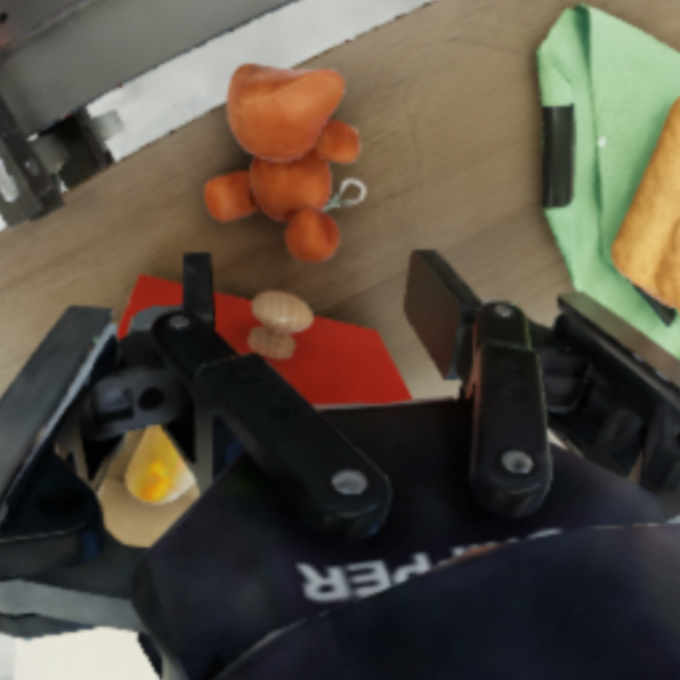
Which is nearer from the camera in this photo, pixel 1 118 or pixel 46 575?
pixel 46 575

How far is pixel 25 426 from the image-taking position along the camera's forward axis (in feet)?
0.264

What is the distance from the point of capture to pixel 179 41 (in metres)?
0.213

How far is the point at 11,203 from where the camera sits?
0.188 meters

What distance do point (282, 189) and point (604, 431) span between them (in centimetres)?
15.1

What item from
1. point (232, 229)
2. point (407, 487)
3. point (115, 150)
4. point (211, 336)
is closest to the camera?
point (407, 487)

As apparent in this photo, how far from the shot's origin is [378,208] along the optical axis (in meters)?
0.269

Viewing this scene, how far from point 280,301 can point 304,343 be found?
0.033 metres

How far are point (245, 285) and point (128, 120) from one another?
0.734 m

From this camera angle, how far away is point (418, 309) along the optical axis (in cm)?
17.0

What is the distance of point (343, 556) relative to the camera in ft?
0.248

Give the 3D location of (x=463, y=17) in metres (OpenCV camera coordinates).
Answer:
(0.061, -0.140, 0.236)

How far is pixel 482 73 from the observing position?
0.818 feet

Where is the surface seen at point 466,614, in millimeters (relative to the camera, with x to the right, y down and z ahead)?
(11, 22, 44)

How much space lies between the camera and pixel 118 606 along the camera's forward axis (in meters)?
0.073

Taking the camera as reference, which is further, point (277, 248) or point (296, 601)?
point (277, 248)

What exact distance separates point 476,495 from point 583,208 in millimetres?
240
